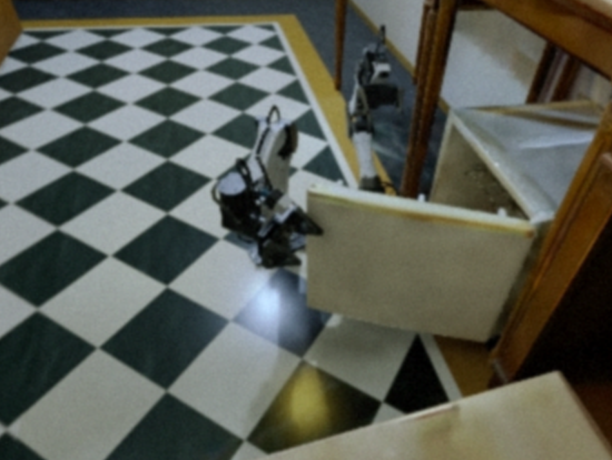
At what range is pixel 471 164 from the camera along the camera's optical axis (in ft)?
4.210

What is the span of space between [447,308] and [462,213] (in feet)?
0.921

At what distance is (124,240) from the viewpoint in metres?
1.484

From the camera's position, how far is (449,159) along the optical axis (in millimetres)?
1257

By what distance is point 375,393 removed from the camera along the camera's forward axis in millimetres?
1082

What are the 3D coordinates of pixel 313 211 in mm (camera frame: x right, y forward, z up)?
(32, 958, 41)

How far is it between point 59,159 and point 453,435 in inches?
68.19

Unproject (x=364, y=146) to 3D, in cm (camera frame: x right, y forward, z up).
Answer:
(22.4, 150.8, 29.1)

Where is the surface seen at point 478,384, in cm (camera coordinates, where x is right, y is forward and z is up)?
(45.0, 108.3, -38.7)

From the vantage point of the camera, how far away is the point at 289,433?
102.7 centimetres

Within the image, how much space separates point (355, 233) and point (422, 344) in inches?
16.64

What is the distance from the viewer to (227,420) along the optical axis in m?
1.056

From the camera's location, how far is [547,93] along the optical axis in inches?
54.79

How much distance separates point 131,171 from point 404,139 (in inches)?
43.47

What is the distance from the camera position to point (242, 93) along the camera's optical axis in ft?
7.254

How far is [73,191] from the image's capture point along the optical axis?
1.666m
